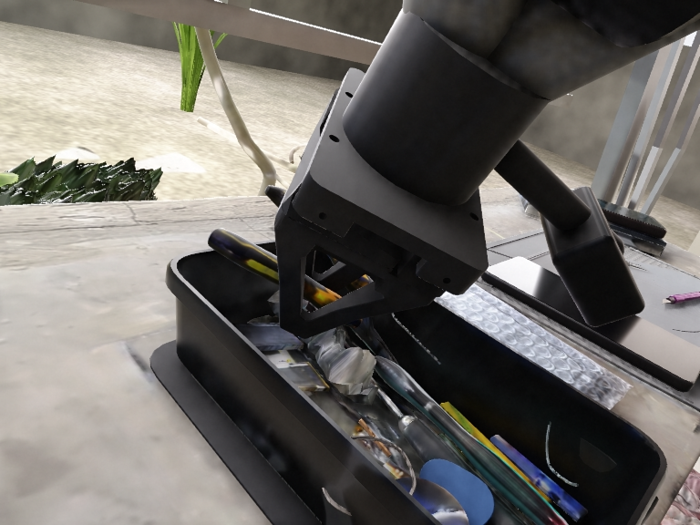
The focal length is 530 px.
A straight line from the crumpled silvery wrapper seen at (351, 375) to point (560, 244) would be 106mm long.
The z-distance from the camera to the crumpled silvery wrapper seen at (351, 375) is 240mm.
Point (550, 202) and point (15, 386) are 219mm apart.
From the viewpoint of this photo, point (560, 244) is 199mm away.
